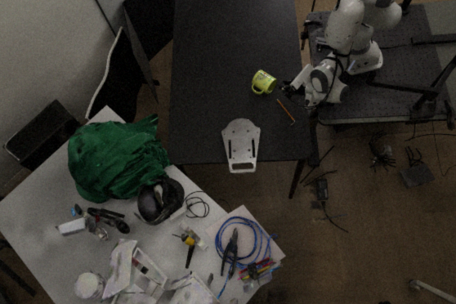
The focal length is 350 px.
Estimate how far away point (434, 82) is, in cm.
143.9
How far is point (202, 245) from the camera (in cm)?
153.8
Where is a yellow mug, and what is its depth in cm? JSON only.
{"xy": [259, 80], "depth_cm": 174.3}
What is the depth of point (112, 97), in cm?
233.8
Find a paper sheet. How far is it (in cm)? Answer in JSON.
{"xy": [248, 236], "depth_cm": 155.5}
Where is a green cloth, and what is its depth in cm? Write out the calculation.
Pixel: (111, 149)
Edges: (67, 167), (166, 152)
Apparent span = sqrt((166 - 67)^2 + (167 - 152)^2) = 100 px
Actual span: about 44.8 cm
Depth = focal length * actual span / apparent span = 350 * 44.8 / 100 = 156.8 cm
